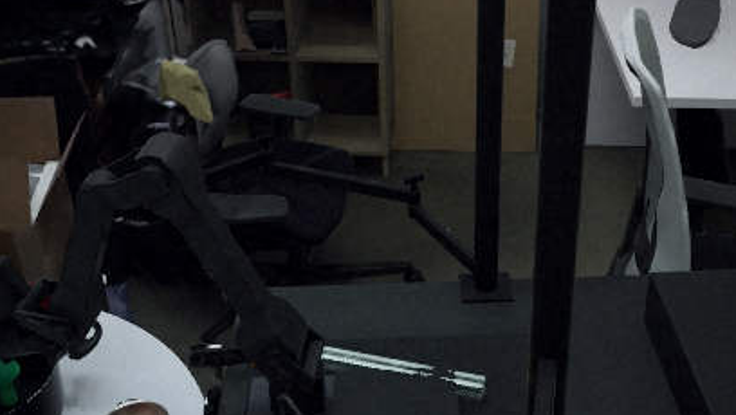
Going straight from point [130, 378] to the desk chair at [673, 217] covers 0.98 m.
Looking through the camera, the desk chair at [673, 217] is about 1.75 m away.
The photo places point [130, 378] at a depth of 1.53 m.
Between point [569, 183] and point [504, 367], the one lying at greater depth is point [504, 367].
Of point [399, 255] and point [659, 284], the more remote from the camera is point [399, 255].
Relative to the camera, point [118, 129] sits at a depth of 2.84 m.
